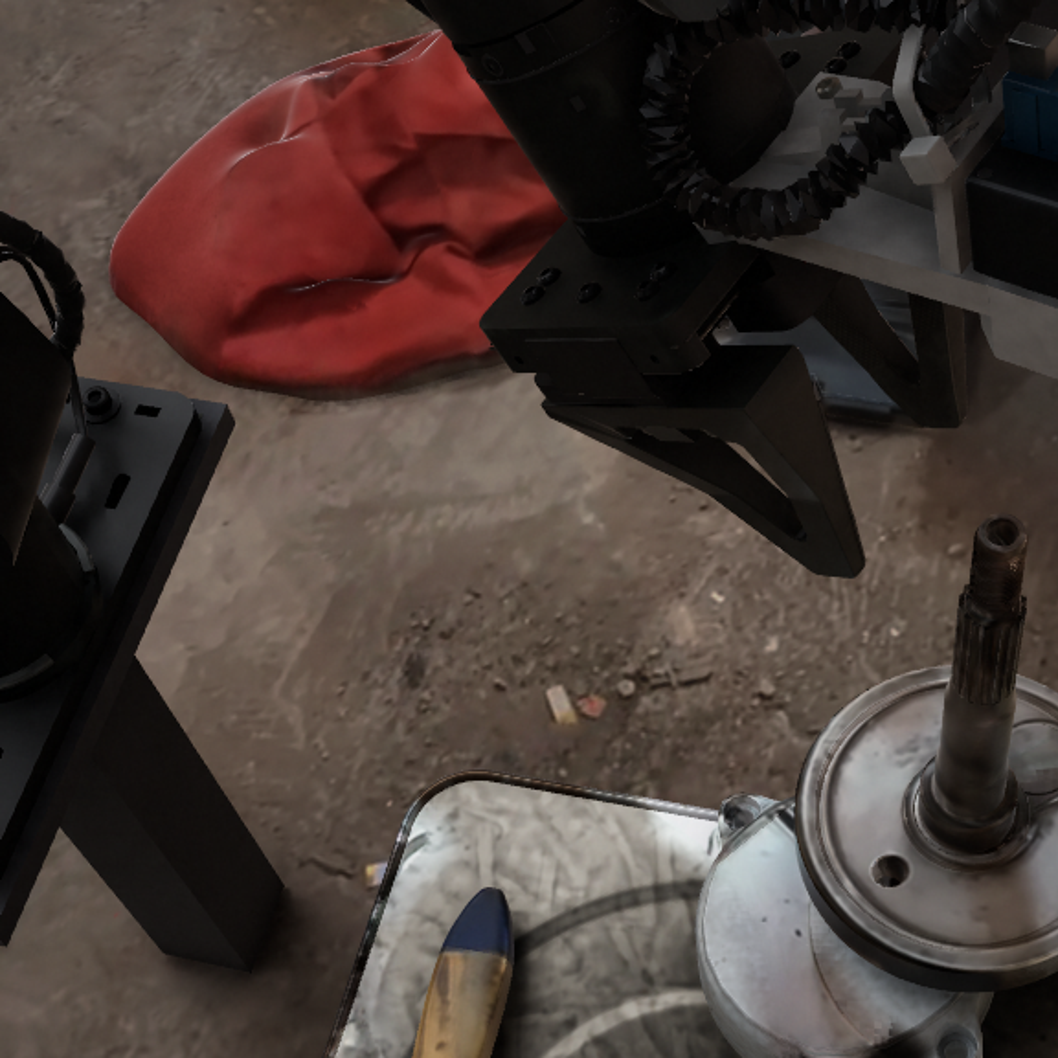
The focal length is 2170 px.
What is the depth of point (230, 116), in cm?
118.6
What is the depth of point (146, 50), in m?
1.272
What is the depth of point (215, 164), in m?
1.148
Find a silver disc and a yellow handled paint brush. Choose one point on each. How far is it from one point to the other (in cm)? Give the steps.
Silver disc: pixel (928, 779), depth ≈ 61.4 cm
Yellow handled paint brush: pixel (454, 1029), depth ≈ 63.7 cm
Gap in the image plane ≈ 15.6 cm
Depth gap = 63.7 - 61.4 = 2.3 cm
Distance = √(gap in the image plane² + depth gap²) = √(15.6² + 2.3²) = 15.8 cm
